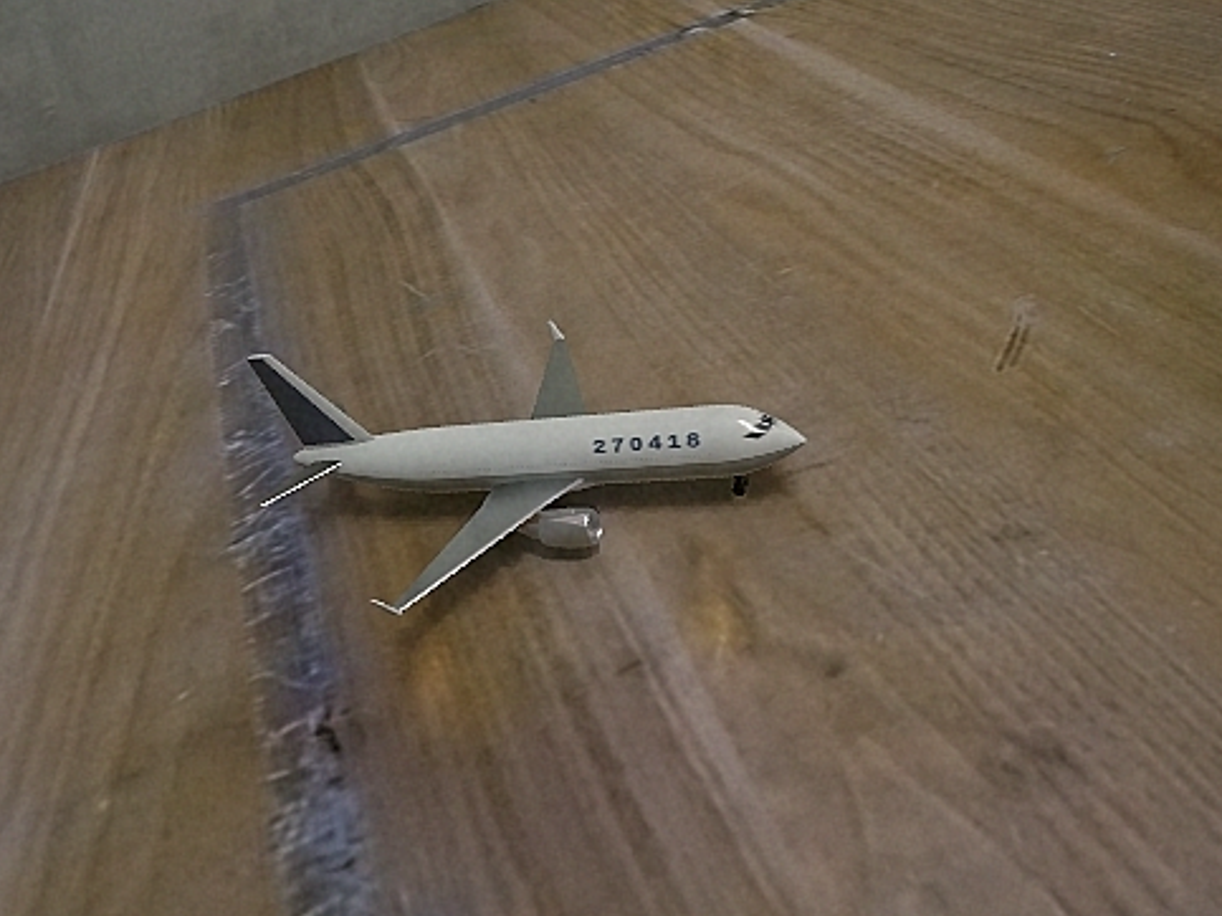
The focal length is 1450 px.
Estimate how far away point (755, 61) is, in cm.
64.3
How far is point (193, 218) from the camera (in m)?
0.70
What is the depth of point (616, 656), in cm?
31.3
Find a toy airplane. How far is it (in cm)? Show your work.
Location: (595, 449)
Edge pixels: (270, 491), (796, 432)
Apparent span = √((796 − 270)² + (491 − 432)²) = 529 px
Real span ≈ 13.8 cm
Depth = focal length × real span / apparent span = 1450 × 13.8 / 529 = 37.8 cm
